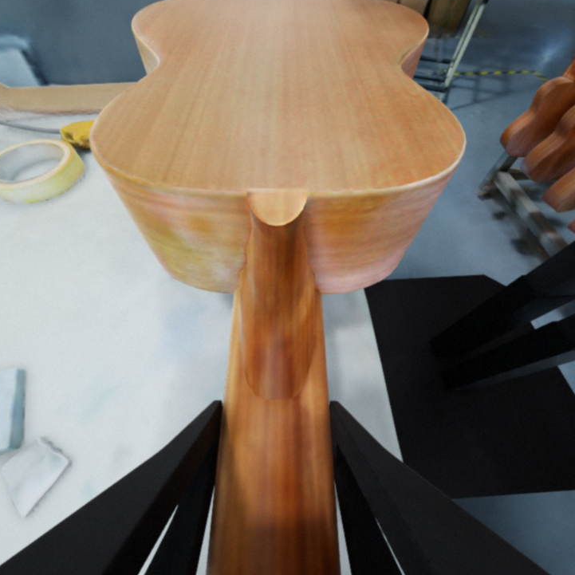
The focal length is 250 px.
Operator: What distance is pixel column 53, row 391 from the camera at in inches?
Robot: 7.0 inches
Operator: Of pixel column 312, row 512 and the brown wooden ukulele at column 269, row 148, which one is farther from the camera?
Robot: the brown wooden ukulele at column 269, row 148
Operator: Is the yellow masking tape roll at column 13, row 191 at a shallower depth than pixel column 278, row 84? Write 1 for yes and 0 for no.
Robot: 0
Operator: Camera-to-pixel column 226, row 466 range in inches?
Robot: 3.1 inches
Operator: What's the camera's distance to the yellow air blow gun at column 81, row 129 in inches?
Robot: 13.1 inches
